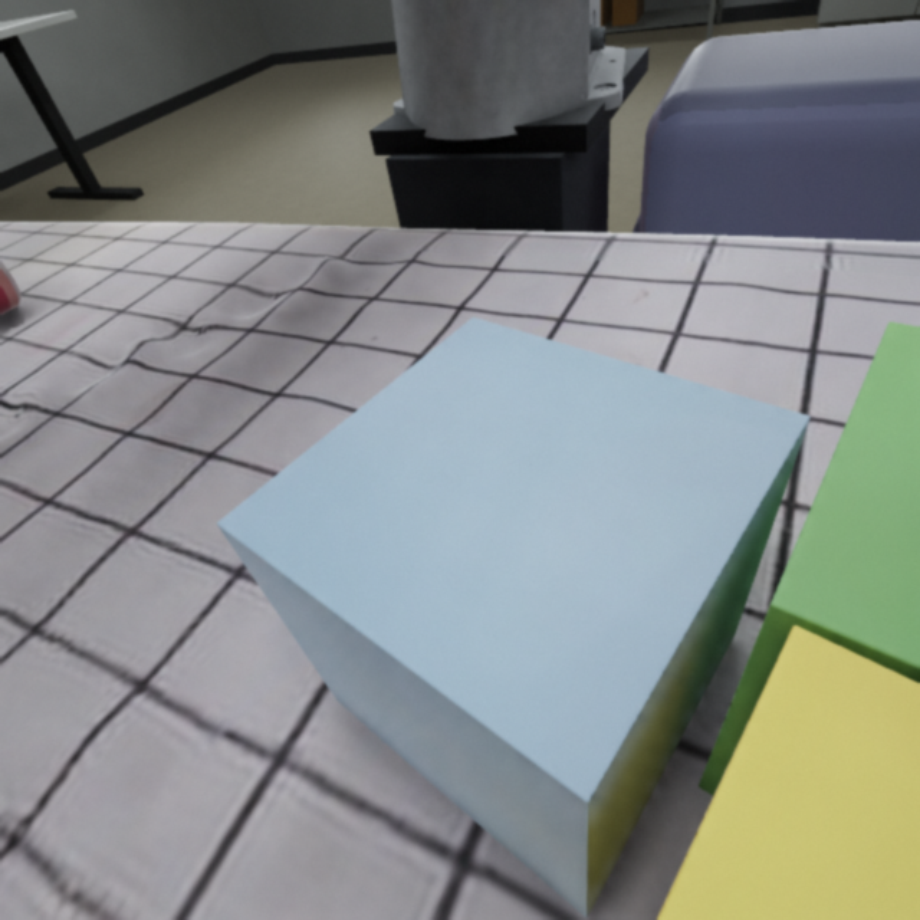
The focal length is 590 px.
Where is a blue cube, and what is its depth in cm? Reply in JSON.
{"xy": [473, 546], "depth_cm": 8.7}
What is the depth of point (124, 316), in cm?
32.7
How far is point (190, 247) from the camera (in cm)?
38.3
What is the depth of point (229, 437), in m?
0.232
